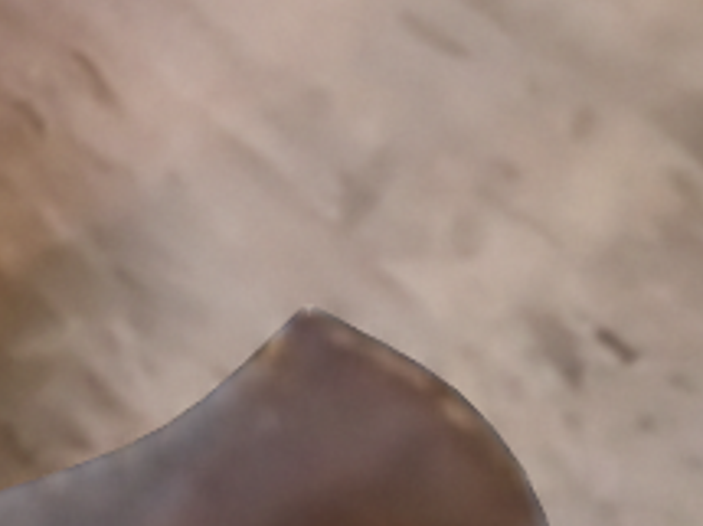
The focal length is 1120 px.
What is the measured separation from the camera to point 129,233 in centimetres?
18.1

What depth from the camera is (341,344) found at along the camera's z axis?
0.10 meters

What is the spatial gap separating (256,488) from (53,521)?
17 mm

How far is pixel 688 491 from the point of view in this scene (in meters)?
0.17

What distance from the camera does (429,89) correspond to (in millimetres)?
200

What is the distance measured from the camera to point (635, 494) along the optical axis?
169mm

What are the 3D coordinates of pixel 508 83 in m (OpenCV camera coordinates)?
(0.026, -0.030, 0.202)

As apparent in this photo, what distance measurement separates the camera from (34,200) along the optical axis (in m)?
0.18

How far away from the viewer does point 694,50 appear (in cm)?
20.9

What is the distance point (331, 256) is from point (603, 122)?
54 millimetres

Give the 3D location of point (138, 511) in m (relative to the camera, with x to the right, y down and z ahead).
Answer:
(-0.018, 0.021, 0.091)

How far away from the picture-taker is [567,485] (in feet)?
0.55

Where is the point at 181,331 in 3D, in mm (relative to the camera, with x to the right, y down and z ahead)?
(-27, 11, 174)

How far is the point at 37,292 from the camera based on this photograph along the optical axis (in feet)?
0.57
